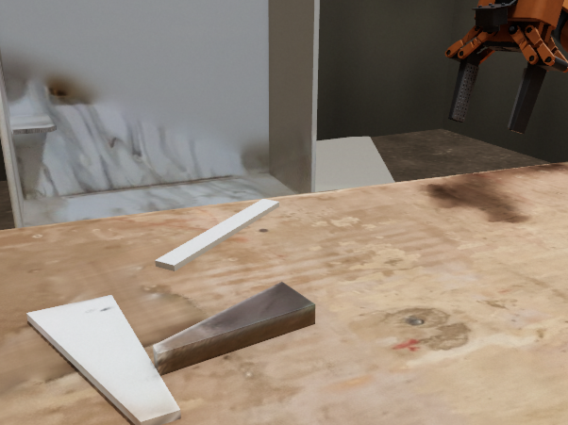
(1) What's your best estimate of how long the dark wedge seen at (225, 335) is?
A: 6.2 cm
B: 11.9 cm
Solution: B
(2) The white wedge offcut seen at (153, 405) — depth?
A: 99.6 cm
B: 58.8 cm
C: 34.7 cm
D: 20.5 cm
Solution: C
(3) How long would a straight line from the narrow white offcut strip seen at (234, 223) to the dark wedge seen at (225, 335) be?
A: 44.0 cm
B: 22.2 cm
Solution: B
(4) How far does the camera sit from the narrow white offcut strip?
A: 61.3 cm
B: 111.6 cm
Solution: A
